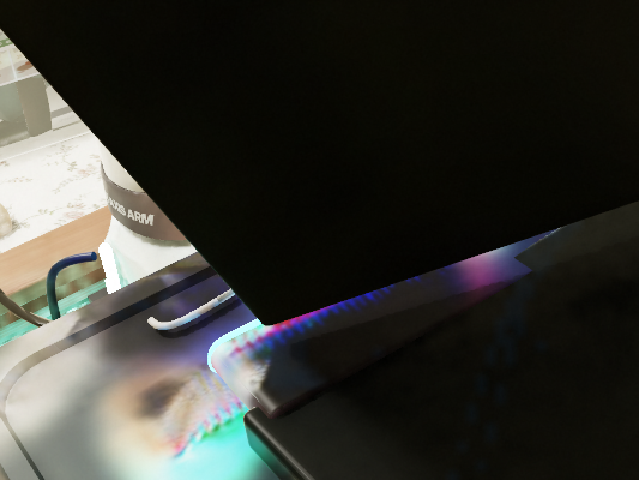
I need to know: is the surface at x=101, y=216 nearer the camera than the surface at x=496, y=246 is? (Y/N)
N.
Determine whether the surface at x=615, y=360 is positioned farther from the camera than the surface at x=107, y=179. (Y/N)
N.
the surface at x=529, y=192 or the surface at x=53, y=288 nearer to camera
The surface at x=529, y=192 is nearer.
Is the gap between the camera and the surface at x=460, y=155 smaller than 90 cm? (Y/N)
Y.
